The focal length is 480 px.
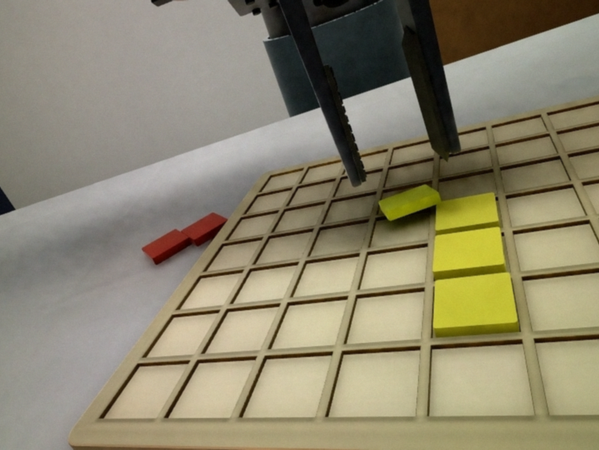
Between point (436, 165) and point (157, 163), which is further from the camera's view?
point (157, 163)

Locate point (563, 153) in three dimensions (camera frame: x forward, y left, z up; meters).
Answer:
(0.225, -0.125, 0.034)

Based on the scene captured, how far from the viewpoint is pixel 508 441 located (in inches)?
4.51

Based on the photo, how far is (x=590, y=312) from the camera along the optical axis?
14.2cm

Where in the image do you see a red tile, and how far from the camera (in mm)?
(215,221), 302 mm

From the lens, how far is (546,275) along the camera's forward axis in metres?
0.16

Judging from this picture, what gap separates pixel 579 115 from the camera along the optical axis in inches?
10.19

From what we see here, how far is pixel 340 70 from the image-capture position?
1.828 ft

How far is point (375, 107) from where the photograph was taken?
0.43m

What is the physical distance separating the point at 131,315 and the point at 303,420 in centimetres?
13.7

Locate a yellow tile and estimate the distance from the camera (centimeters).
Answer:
[411,198], 22.1 centimeters

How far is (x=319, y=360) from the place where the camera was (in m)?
0.16

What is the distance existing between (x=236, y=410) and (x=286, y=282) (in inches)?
2.77

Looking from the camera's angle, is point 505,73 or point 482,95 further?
point 505,73

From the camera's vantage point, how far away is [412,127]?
1.141 ft

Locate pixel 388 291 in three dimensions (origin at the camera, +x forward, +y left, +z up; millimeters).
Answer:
(180, -34, -25)

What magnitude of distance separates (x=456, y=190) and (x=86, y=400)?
7.51 inches

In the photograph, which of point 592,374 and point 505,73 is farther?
point 505,73

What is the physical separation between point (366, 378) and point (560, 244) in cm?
8.7
